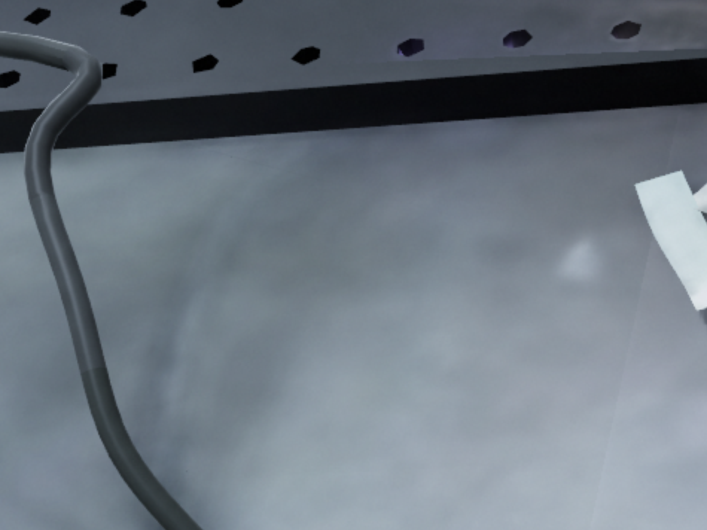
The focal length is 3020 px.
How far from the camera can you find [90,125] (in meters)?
0.713

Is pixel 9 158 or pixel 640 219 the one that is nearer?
pixel 640 219

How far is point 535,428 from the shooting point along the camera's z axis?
602mm

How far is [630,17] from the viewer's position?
68.0 centimetres

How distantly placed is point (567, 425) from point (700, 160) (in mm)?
84

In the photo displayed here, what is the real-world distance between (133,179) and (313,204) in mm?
50

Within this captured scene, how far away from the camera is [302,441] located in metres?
0.617

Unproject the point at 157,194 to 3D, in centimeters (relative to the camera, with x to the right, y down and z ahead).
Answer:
(-4.5, -1.6, 69.6)

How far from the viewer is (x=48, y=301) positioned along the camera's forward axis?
0.675m

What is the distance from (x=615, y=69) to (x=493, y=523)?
5.11 inches

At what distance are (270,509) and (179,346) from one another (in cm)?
6.1

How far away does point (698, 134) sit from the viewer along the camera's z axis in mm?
661

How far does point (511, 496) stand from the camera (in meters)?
0.588

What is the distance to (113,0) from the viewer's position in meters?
0.741

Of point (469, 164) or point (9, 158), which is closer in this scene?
point (469, 164)

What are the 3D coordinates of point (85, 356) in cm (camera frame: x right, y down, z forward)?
(-5.3, 1.8, 59.9)

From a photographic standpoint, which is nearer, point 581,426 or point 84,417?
point 581,426
